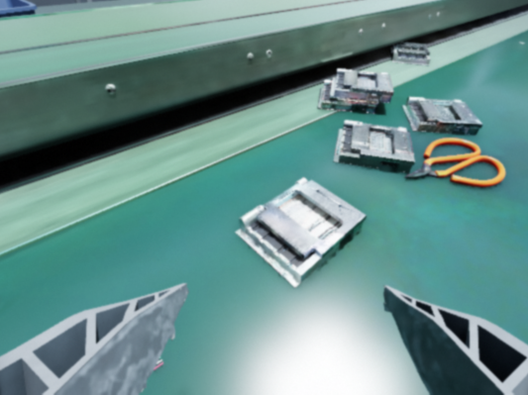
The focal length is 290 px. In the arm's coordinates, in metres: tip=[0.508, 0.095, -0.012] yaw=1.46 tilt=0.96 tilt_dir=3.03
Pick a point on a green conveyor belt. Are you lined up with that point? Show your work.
Green conveyor belt: at (59, 56)
Going straight down, the gripper lands at: (284, 365)
Error right in the image ~ -0.244 m
Error up in the image ~ 0.266 m
Image right, in the arm's axes = (cos(yaw), sin(yaw)) = (cos(1.46), sin(1.46)) = (0.111, 0.994)
Image up, in the arm's axes = (-sin(yaw), cos(yaw)) = (-0.994, 0.111)
Move = error right * image right + error up * image up = -0.244 * (0.111, 0.994) + 0.266 * (-0.994, 0.111) = (-0.291, -0.213) m
New position = tip + move = (0.508, 0.095) + (-0.291, -0.213) = (0.217, -0.118) m
Length of the move = sqrt((-0.291)**2 + (-0.213)**2) = 0.361 m
Lined up (within 0.02 m)? 0.361 >= 0.02, so no
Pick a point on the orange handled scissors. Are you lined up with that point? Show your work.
Orange handled scissors: at (475, 148)
Going straight down, the gripper lands at: (284, 365)
Error right in the image ~ 0.231 m
Error up in the image ~ 0.242 m
Image right, in the arm's axes = (cos(yaw), sin(yaw)) = (cos(1.46), sin(1.46)) = (0.111, 0.994)
Image up, in the arm's axes = (-sin(yaw), cos(yaw)) = (-0.994, 0.111)
Move = error right * image right + error up * image up = 0.231 * (0.111, 0.994) + 0.242 * (-0.994, 0.111) = (-0.215, 0.256) m
New position = tip + move = (0.508, 0.095) + (-0.215, 0.256) = (0.293, 0.351) m
Length of the move = sqrt((-0.215)**2 + 0.256**2) = 0.334 m
Lined up (within 0.02 m)? 0.334 >= 0.02, so no
